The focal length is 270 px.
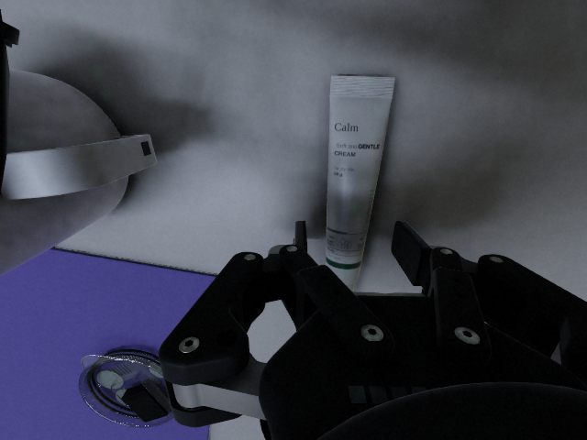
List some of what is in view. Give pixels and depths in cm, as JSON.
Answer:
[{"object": "clear mug lid", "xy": [119, 391], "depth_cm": 22.7}]

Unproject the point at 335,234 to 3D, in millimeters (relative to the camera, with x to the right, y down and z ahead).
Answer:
(25, 9, 163)

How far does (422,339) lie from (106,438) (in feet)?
1.114

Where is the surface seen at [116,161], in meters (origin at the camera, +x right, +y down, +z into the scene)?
(-0.071, -0.023, 0.108)

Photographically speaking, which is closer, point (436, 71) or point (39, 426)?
point (436, 71)

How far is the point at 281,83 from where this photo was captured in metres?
0.149

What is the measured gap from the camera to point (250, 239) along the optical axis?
0.185 meters

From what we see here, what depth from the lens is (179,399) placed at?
74 millimetres

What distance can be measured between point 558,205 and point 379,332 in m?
0.183

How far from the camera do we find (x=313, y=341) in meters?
0.077

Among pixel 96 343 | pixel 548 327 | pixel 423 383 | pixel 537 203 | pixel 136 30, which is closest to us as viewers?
pixel 423 383

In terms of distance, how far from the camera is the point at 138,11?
0.138 meters

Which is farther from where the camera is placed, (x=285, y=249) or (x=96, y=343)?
(x=96, y=343)

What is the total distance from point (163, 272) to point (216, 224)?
55mm

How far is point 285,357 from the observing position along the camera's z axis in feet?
0.238

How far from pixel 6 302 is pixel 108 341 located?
78mm

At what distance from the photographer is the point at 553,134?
157mm

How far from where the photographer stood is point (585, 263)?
0.189 metres
